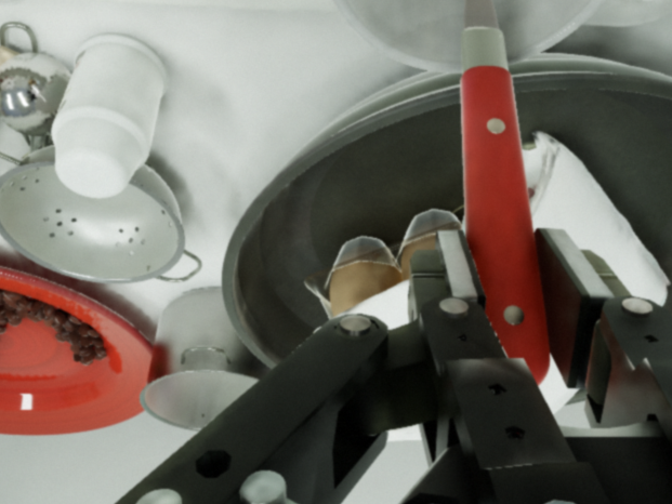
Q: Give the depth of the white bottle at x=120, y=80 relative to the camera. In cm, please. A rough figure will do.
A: 29 cm
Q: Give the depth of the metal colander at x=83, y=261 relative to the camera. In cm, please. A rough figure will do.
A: 39 cm
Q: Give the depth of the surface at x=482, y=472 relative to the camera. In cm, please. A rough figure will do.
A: 8 cm
